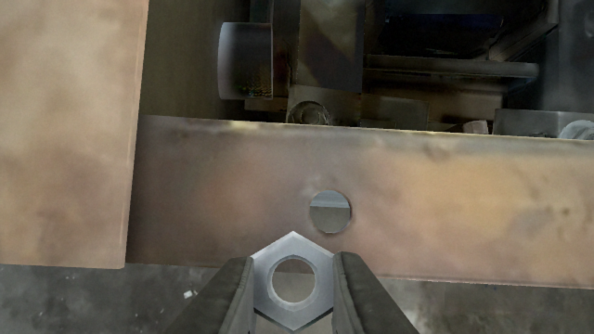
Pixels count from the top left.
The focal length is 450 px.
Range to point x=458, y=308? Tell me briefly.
I'd estimate 1065 mm.
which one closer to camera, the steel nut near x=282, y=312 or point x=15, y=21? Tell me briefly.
The nearer one is the steel nut near x=282, y=312.
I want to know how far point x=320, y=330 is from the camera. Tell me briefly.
Around 1058 mm.
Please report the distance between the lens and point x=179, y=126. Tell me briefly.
Close to 116 mm.
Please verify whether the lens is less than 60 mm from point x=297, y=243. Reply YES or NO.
NO
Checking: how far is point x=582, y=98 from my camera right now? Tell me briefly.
Roughly 300 mm from the viewpoint.
